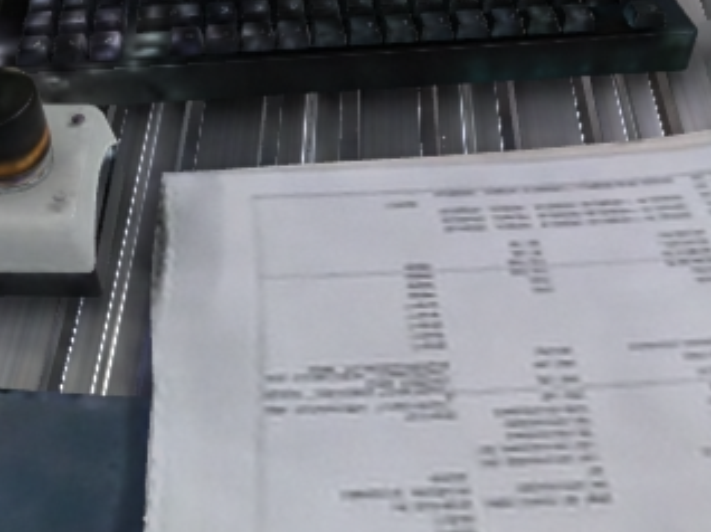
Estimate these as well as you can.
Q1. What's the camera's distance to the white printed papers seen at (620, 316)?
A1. 15.8 in.

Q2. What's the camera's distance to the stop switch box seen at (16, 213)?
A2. 14.3 in.

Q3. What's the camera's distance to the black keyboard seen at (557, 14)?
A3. 19.2 in.

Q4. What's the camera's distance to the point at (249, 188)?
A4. 17.0 in.

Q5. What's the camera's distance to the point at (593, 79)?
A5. 19.6 in.

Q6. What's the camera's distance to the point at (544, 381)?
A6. 14.9 in.

